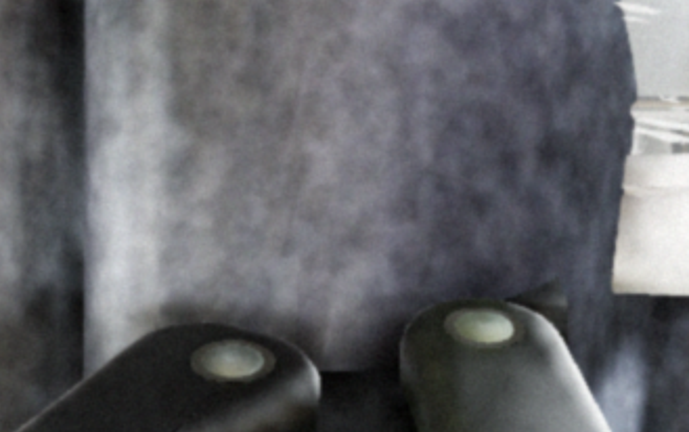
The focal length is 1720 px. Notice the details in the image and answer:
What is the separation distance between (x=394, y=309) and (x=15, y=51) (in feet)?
0.127

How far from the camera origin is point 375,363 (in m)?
0.130

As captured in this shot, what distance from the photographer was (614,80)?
14.4 centimetres

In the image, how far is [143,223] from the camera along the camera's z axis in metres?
0.131

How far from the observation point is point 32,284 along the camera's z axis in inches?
5.63

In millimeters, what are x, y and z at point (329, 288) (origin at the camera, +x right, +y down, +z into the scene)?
(-1, 5, 130)

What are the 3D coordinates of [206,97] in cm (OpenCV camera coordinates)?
(-1.0, -0.9, 13.0)

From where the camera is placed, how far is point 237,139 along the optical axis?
0.129 meters

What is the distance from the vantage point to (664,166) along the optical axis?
0.149 meters

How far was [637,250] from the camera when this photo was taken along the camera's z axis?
0.490 ft

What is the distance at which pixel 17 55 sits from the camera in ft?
0.464

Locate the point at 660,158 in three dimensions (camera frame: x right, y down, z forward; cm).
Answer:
(2.7, -0.5, 14.9)

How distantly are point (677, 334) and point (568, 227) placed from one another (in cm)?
2.8

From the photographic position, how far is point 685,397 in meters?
0.161
